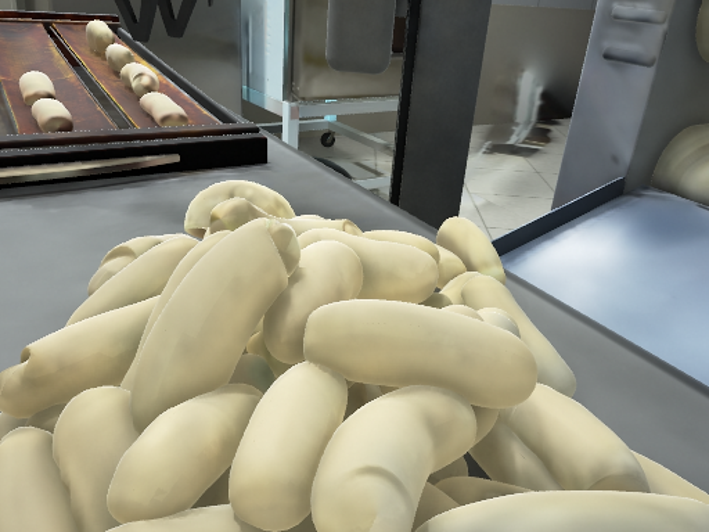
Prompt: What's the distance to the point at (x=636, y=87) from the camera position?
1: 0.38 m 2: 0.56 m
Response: 2

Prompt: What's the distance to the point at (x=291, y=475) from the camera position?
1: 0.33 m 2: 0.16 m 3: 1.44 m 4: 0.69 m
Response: 2

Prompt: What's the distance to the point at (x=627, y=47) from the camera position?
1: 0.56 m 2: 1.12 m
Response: 1

